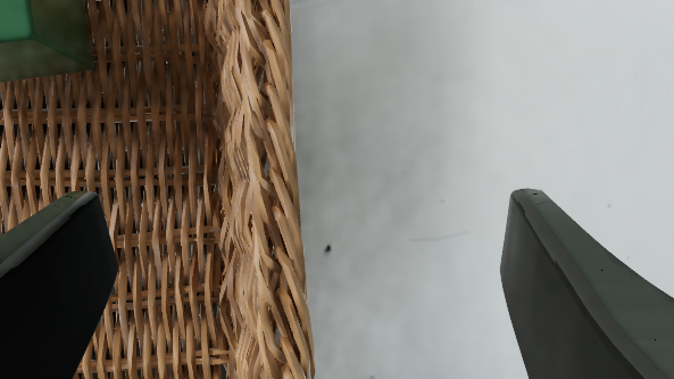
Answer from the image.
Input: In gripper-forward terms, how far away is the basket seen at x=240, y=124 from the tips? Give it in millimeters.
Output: 82 mm
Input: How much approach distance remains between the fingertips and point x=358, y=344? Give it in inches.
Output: 3 in
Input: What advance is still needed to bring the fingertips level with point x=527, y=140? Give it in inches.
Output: 5 in
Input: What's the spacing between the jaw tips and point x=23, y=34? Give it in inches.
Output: 5 in
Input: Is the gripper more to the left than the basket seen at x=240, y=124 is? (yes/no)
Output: no
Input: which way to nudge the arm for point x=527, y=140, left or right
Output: right
